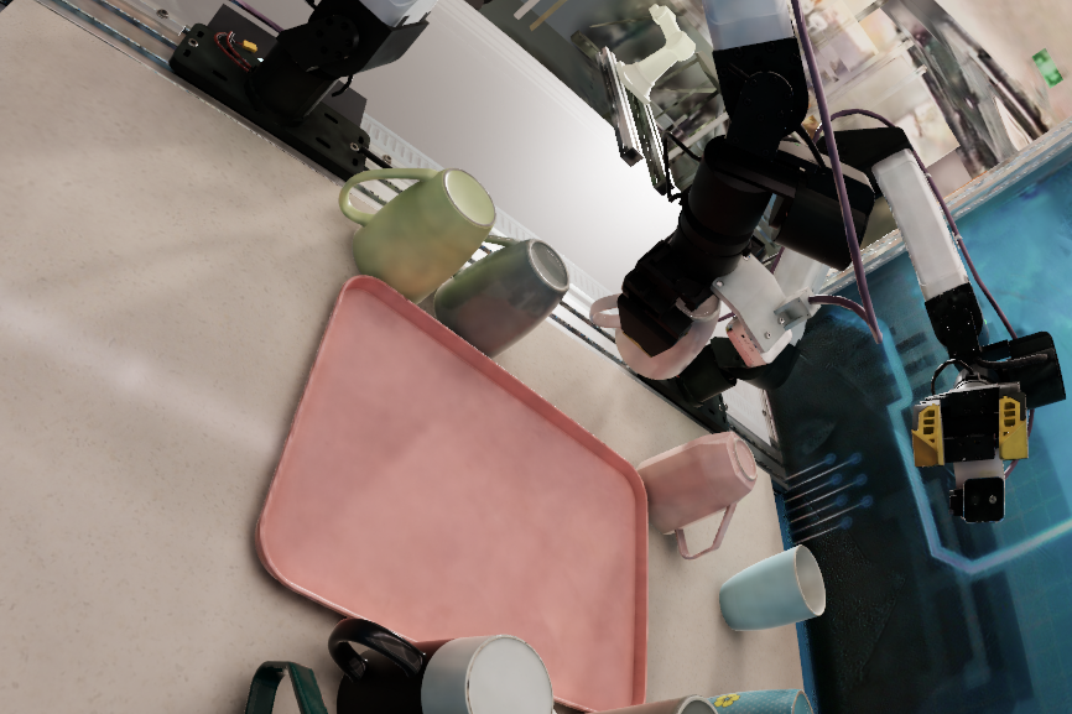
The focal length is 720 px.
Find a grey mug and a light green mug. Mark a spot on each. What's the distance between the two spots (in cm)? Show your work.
Grey mug: pixel (526, 293), depth: about 57.2 cm
Light green mug: pixel (386, 245), depth: about 55.9 cm
Gap in the image plane: about 11.8 cm
Depth gap = 57.2 - 55.9 = 1.3 cm
Straight-line distance = sqrt(gap in the image plane^2 + depth gap^2) = sqrt(11.8^2 + 1.3^2) = 11.9 cm
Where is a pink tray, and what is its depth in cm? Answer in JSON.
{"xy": [489, 500], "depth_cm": 55.4}
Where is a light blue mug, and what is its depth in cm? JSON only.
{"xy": [780, 577], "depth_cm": 66.5}
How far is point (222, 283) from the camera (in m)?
0.482
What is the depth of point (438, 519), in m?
0.510
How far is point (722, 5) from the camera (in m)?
0.393
